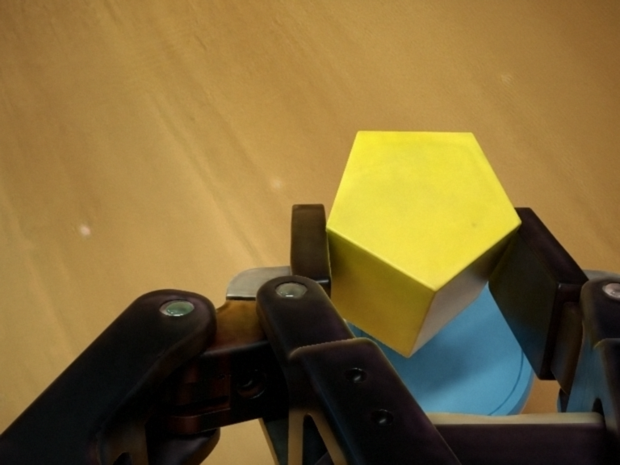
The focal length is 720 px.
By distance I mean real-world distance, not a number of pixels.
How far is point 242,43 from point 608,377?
1.001 feet

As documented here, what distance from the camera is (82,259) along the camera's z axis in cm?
31.4

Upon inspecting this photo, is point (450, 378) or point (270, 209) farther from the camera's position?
point (270, 209)

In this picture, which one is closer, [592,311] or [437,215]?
[592,311]

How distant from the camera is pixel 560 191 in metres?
0.333

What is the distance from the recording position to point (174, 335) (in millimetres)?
106

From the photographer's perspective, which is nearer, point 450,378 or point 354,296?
point 354,296

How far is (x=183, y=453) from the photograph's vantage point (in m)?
0.116

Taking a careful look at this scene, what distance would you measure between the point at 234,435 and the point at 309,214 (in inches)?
6.13

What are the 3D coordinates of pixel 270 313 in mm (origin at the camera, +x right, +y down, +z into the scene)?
(-6, 13, 113)

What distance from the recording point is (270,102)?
13.86 inches

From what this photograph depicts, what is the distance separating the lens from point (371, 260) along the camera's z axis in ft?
0.473

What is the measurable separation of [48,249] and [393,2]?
216 millimetres

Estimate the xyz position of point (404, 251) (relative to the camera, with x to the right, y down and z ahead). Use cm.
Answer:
(1.9, 0.4, 14.2)

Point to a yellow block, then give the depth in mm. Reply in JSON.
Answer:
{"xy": [421, 252], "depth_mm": 142}

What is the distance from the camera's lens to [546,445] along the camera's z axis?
0.298ft

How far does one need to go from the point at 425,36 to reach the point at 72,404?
32.0 cm

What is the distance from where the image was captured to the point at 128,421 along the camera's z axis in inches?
3.73
